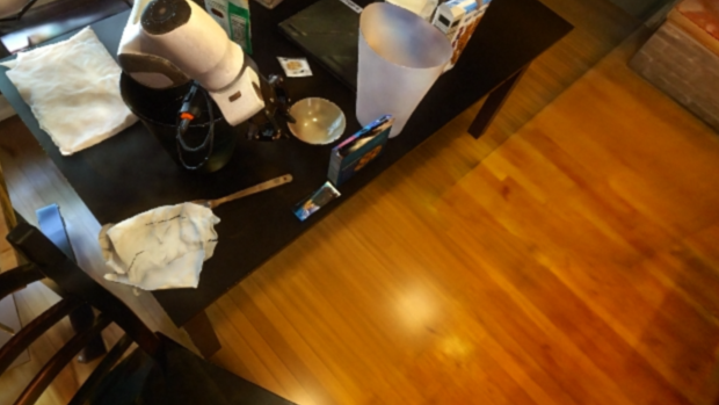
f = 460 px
Seen from the camera, the translucent white bin at x=391, y=69 lies at a depth of 1.10 m.
Measured from the camera, the wooden spoon at x=262, y=187 is 1.21 m away.
From where the picture was taken, the white cloth at x=85, y=81 is about 1.25 m away.
The distance between the lens and pixel x=529, y=129 is 2.52 m.
Depth comparison of pixel x=130, y=288 and pixel x=306, y=116: the farther is pixel x=130, y=288.
Of pixel x=654, y=354 and pixel x=360, y=69, the one sitting further away is pixel x=654, y=354.
Between pixel x=280, y=185 and pixel x=506, y=24, the greater distance from the camera belongs to pixel x=506, y=24.
The distance separating the translucent white bin at x=391, y=69 and the white cloth at x=85, y=81 is roughly 0.86 m.
